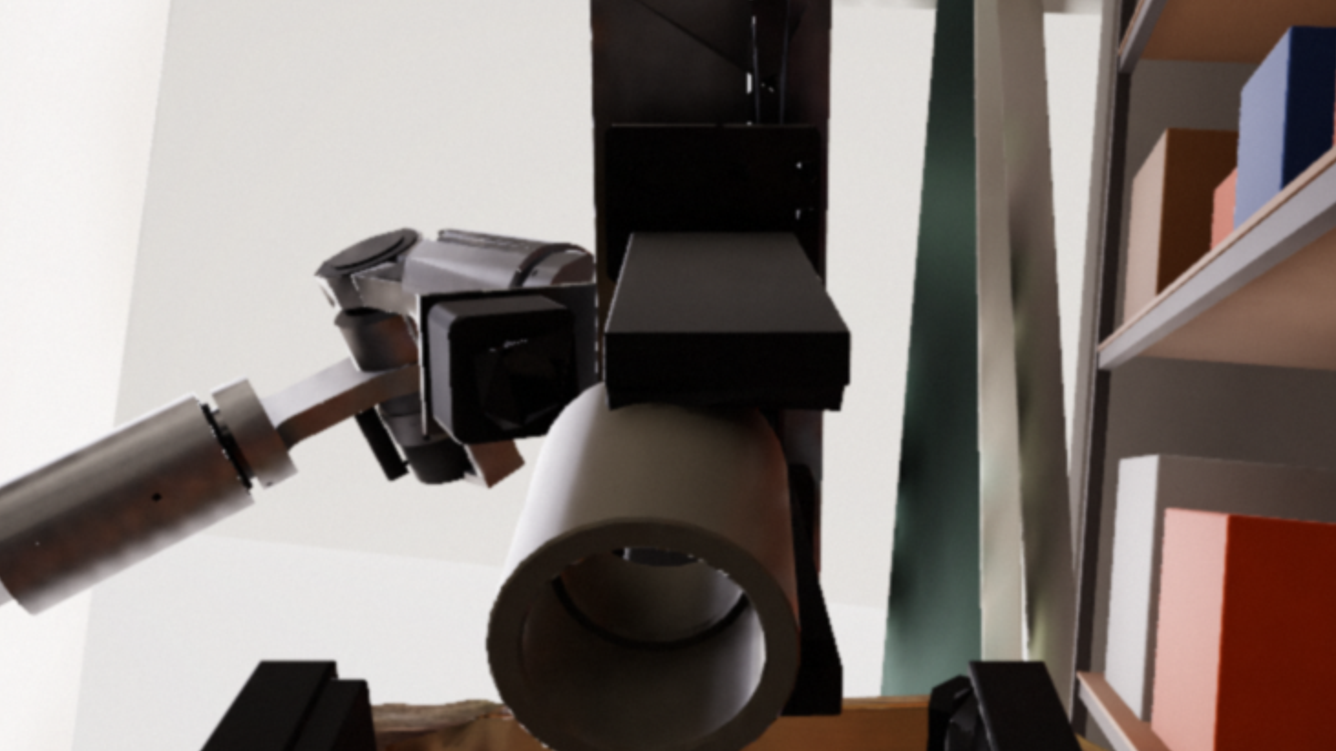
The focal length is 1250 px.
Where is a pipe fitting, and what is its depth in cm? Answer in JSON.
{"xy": [669, 680], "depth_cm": 14.4}
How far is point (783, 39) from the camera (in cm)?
22.4
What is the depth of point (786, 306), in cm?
15.9
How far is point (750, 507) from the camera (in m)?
0.133
